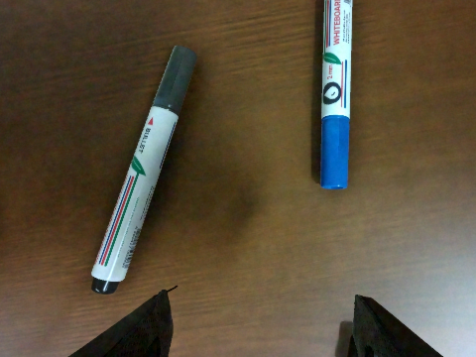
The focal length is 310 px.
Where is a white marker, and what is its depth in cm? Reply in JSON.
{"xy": [337, 78], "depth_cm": 16.5}
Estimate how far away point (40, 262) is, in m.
0.172
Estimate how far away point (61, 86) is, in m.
0.187
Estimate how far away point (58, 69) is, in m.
0.189
